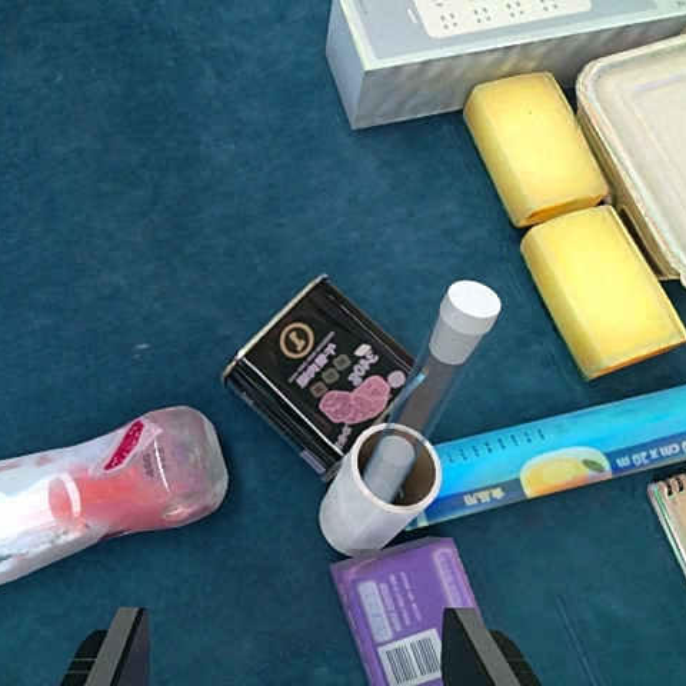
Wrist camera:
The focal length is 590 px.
Quick one: lateral offset from the jaws to the yellow sponge at pixel <516, 140>?
A. right 0.17 m
B. left 0.17 m
-> A
In the robot's wrist image, does the tool tip move up or down to aim at the yellow sponge at pixel <516, 140>?
A. down
B. up
-> B
To center the gripper's aim on the clear cylinder at pixel <436, 353>, which vertical direction in the camera picture?
A. down
B. up
-> B
How much approach distance remains between the fingertips and the long blue roll at pixel <546, 466>?
A. 0.20 m
B. 0.29 m
C. 0.43 m
-> A
Estimate how much forward motion is left before the fingertips come level with the yellow sponge at pixel <516, 140>.
A. 0.44 m
B. 0.21 m
C. 0.15 m
D. 0.31 m
-> D
In the image, to point at the spot at <340, 680>, up or down for the end effector?
A. down
B. up
-> A
which direction should the robot hand go, and how much, to face the spot at <675, 653> straight on
A. left 0.25 m, up 0.15 m
B. right 0.25 m, up 0.15 m
C. left 0.25 m, down 0.15 m
D. right 0.25 m, down 0.15 m
-> D
